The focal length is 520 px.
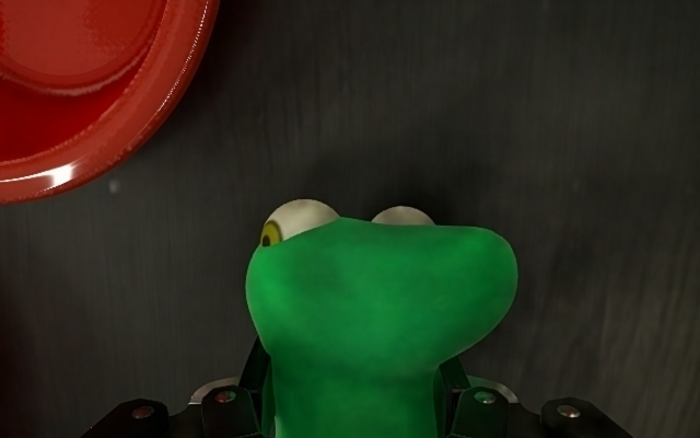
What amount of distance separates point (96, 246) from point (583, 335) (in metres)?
0.206

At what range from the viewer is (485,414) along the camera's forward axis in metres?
0.121

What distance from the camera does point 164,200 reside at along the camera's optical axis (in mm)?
219

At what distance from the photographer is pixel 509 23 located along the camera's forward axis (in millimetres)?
187

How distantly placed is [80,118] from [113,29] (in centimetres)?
4.0

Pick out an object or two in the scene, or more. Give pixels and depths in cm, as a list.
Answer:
- green toy (386, 303): 12.0 cm

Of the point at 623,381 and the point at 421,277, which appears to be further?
the point at 623,381

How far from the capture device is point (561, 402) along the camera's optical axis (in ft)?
0.409

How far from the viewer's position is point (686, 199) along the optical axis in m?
0.189

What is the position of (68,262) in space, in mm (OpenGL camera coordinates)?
(-125, -19, -232)

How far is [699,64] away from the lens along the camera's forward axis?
180 mm

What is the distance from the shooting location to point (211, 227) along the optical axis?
0.218 meters

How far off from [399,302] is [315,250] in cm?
2.7

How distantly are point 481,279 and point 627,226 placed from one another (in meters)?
0.108

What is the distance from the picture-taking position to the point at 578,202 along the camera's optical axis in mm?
195

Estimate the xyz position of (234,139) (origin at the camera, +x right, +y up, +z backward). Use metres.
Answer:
(-0.046, 0.032, -0.210)

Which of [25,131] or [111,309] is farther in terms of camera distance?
[111,309]
